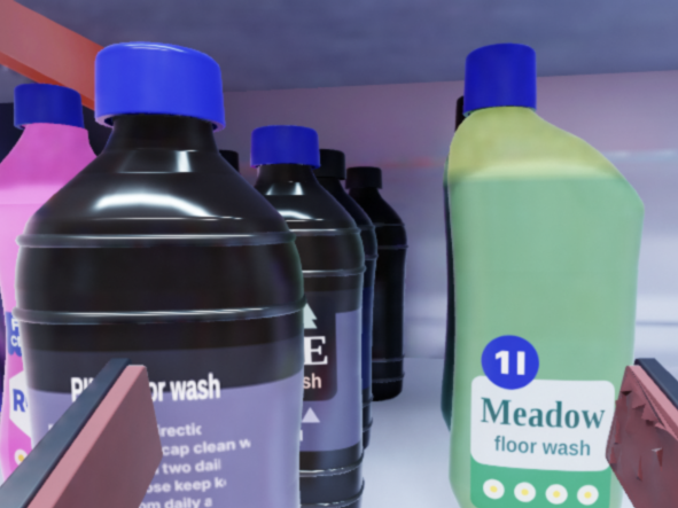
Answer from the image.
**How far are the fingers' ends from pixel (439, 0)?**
Roughly 333 mm.

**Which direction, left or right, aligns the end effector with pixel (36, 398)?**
Left.

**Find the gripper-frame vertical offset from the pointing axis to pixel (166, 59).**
59 mm up.

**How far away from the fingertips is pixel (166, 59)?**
Roughly 97 mm.

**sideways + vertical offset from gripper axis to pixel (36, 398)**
83 mm to the left, then 16 mm down.

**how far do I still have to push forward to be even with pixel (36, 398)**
Roughly 25 mm.

